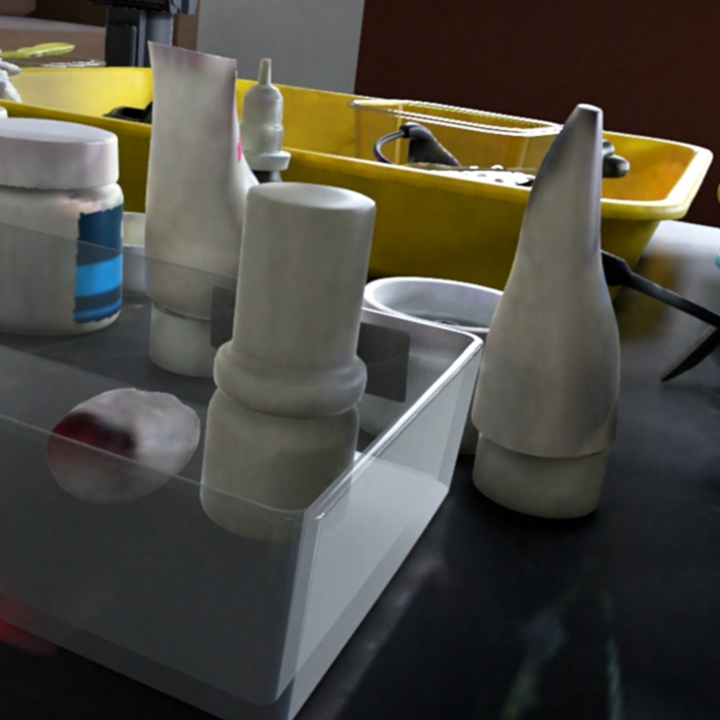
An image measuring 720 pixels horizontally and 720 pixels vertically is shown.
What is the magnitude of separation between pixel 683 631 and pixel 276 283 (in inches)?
3.53

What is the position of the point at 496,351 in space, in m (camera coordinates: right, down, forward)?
(0.027, -0.002, 0.196)

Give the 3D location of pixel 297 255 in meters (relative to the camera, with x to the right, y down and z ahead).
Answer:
(-0.010, -0.017, 0.159)

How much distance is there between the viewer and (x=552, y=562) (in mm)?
186

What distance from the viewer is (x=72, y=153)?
250 mm

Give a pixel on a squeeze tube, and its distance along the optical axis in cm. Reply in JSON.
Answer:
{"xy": [563, 335], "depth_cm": 18.7}

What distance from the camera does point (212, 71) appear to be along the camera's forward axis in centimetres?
21.1

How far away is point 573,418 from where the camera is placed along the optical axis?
19.2 cm

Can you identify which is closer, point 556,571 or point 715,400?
point 556,571

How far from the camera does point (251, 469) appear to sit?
169mm

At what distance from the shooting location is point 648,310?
14.70 inches

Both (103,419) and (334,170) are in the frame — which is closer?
(103,419)

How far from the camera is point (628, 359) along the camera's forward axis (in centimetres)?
31.1

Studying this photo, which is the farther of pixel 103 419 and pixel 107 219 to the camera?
pixel 107 219

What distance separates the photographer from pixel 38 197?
24.8 centimetres

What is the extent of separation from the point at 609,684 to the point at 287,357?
0.071m

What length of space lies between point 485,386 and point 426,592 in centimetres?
4.7

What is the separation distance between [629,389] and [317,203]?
154 millimetres
